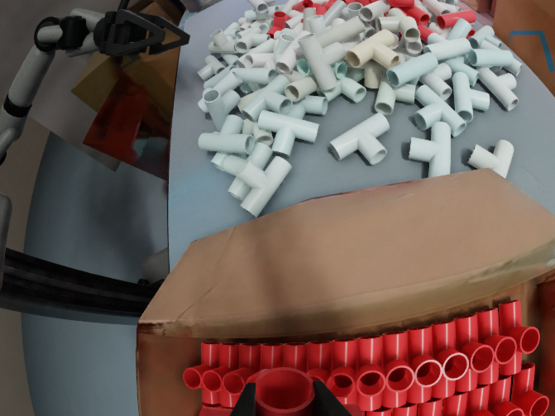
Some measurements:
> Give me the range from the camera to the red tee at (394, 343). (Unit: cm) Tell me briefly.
18.5 cm or so.
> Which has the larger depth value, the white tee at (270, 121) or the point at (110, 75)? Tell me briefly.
It's the point at (110, 75).
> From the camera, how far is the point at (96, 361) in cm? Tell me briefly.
102.7 cm, roughly.
